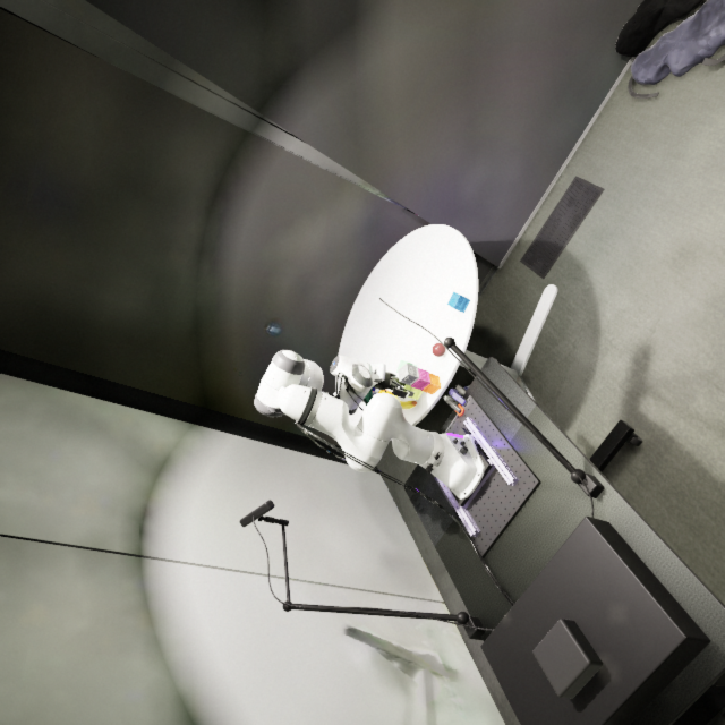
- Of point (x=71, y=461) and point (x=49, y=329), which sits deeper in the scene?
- Point (x=49, y=329)
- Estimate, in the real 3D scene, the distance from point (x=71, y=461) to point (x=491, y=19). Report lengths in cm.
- Approximately 263 cm
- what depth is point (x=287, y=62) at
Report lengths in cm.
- Approximately 264 cm
